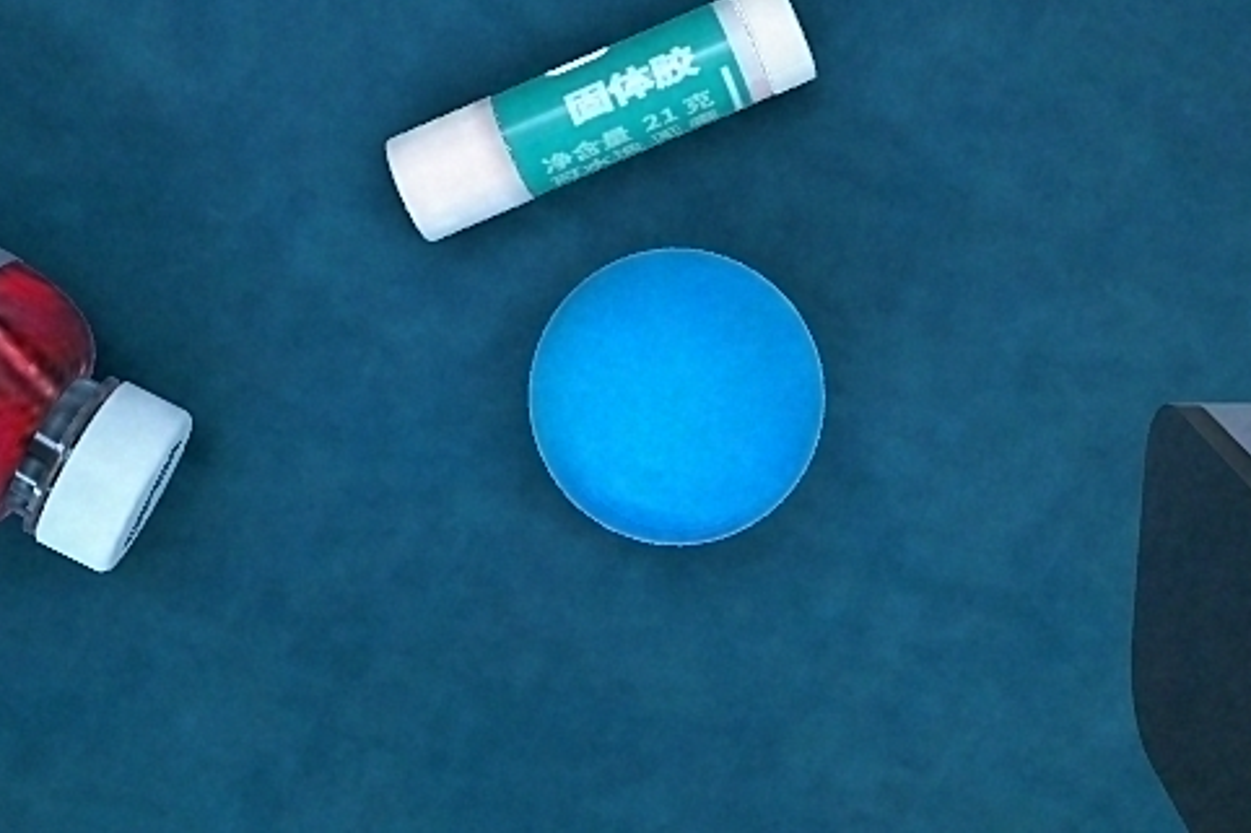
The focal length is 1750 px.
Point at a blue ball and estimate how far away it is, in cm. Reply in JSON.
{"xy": [689, 437], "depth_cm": 35.0}
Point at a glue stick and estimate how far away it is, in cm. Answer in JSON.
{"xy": [580, 118], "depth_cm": 38.1}
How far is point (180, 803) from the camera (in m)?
0.43
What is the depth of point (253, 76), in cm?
40.6
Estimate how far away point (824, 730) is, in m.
0.42
